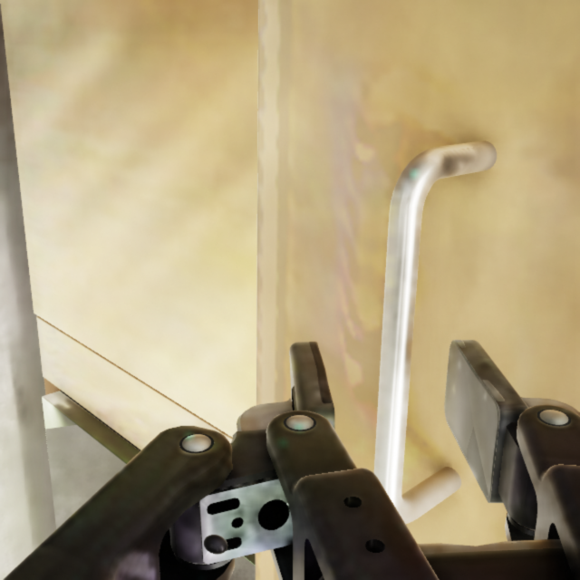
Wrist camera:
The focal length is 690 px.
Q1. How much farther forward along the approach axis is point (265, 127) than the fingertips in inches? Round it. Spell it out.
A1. Four inches

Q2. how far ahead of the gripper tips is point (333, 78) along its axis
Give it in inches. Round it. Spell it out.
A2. Three inches

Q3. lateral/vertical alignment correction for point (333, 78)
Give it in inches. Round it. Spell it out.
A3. Left zero inches, up three inches

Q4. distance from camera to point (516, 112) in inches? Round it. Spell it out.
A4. Seven inches

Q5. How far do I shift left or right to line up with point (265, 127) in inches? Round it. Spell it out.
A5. Left one inch

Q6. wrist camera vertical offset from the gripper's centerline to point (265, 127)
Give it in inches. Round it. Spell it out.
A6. Up two inches

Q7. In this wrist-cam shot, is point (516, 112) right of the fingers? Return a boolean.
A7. True

